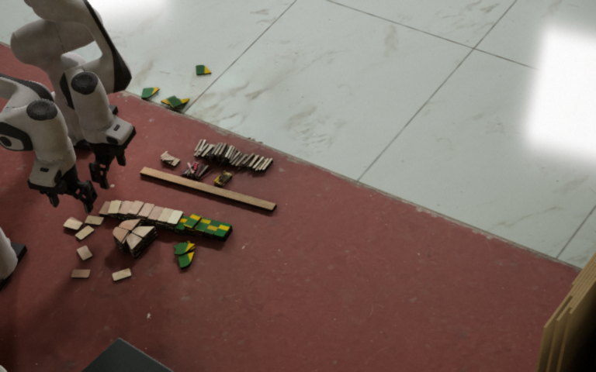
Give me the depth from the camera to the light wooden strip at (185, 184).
4.56m
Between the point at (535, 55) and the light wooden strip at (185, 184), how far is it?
1.06m
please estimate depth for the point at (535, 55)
4.76m
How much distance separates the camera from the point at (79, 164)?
4.70m
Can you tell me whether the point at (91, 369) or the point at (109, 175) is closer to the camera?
The point at (91, 369)
